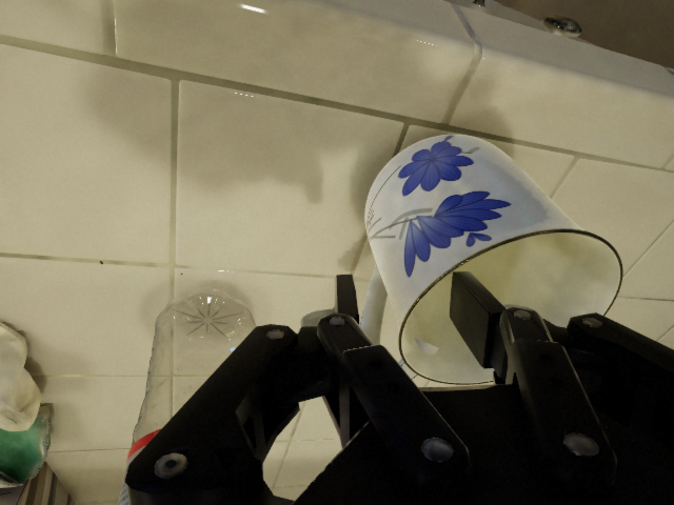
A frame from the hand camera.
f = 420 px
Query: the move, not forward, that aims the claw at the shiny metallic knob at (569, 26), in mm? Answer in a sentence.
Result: I'd say 156 millimetres to the right and 129 millimetres up.
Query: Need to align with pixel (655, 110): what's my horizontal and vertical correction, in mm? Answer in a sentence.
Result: Correction is 154 millimetres to the right and 71 millimetres up.
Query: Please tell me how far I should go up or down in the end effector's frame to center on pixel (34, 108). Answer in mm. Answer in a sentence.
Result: In gripper coordinates, the vertical correction needed to align with pixel (34, 108) is 72 millimetres up.
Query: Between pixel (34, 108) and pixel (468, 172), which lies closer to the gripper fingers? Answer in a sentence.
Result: My pick is pixel (468, 172).
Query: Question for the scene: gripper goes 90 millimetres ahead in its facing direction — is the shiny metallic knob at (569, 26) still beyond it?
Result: Yes
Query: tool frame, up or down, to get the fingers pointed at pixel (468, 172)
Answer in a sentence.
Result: In gripper coordinates, pointing straight at pixel (468, 172) requires the gripper to move up.
